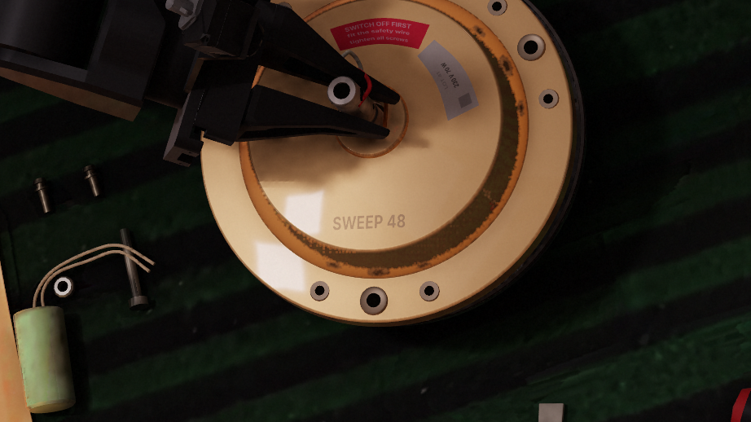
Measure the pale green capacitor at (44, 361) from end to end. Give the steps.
Physical size ≈ 5.7 cm
Edge pixels: (37, 307), (52, 412)
Apparent size = sqrt((52 - 37)^2 + (412 - 307)^2) = 106 px
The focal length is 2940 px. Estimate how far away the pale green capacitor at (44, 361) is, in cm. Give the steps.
Distance = focal length * physical size / apparent size = 2940 * 5.7 / 106 = 158.1 cm
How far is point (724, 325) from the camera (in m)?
1.51
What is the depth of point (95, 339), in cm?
160.3
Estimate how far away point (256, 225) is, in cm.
151.6
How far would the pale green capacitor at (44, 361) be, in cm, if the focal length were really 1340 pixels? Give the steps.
Distance = focal length * physical size / apparent size = 1340 * 5.7 / 106 = 72.1 cm
